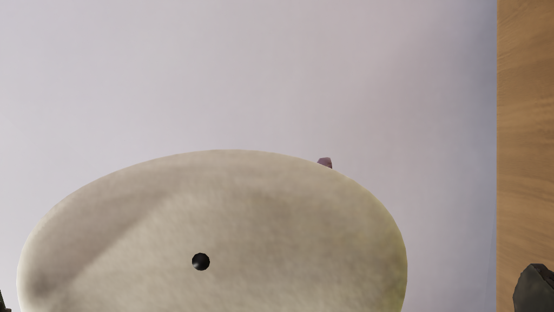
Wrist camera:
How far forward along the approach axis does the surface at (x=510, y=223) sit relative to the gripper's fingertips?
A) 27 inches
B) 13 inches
B)
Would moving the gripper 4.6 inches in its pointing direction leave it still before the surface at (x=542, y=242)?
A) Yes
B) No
A)
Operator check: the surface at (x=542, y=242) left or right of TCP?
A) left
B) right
B)
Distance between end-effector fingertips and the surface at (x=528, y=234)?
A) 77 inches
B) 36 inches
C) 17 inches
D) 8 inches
C)
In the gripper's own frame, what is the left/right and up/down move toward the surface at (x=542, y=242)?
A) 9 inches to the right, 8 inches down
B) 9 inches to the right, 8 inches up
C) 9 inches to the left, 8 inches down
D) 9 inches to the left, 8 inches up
A)
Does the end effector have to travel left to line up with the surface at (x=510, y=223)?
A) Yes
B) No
B)
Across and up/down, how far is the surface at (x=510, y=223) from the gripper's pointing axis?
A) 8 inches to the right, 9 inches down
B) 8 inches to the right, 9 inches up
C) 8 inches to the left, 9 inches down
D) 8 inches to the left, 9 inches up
A)
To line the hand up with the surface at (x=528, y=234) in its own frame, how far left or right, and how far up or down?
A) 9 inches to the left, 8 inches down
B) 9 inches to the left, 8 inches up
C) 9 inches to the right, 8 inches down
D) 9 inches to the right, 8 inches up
C)
